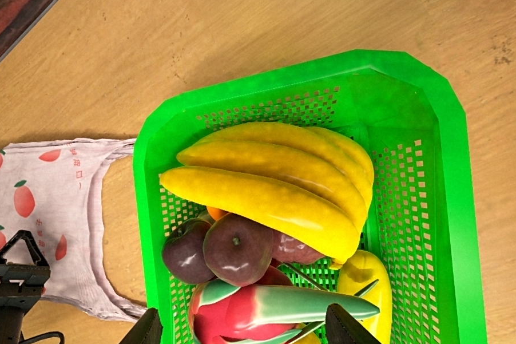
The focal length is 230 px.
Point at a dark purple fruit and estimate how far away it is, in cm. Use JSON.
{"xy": [243, 239], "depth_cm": 17.6}
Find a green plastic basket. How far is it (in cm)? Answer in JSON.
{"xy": [386, 90], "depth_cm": 17.3}
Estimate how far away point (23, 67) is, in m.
0.419
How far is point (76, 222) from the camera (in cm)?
36.3
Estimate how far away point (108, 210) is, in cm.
36.9
